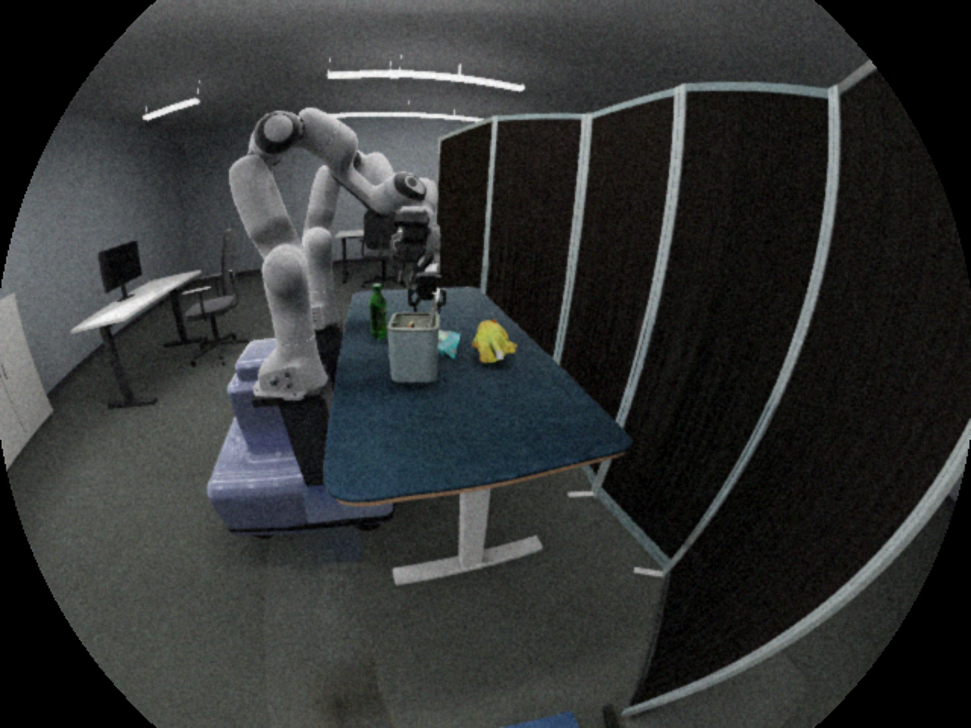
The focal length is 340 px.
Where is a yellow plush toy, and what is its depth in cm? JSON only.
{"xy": [487, 346], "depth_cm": 104.7}
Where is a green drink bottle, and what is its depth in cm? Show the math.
Position in the image: (375, 307)
Edges: (377, 292), (379, 339)
Size in pixels = √((379 − 377)² + (339 − 292)²) = 47 px
Actual size ≈ 17.0 cm
Depth = focal length × actual size ÷ size in pixels = 340 × 17.0 ÷ 47 = 123.0 cm
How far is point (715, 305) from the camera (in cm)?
84.9
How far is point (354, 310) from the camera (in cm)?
146.9
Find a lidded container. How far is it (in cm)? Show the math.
Position in the image: (419, 360)
Edges: (388, 335), (438, 335)
Size in pixels = 438 − 388 = 50 px
Actual size ≈ 13.3 cm
Depth = focal length × actual size ÷ size in pixels = 340 × 13.3 ÷ 50 = 90.4 cm
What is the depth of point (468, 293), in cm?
179.3
